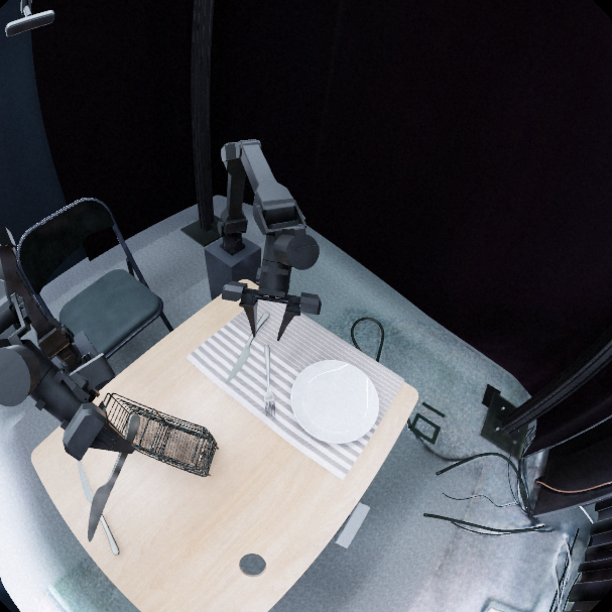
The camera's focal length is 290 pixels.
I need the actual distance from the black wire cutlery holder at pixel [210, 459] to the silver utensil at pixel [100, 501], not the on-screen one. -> Approx. 237 mm
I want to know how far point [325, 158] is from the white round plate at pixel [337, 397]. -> Approx. 1286 mm
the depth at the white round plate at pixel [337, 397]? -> Approx. 639 mm
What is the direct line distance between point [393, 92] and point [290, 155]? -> Approx. 770 mm
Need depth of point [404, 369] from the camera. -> Approx. 1426 mm
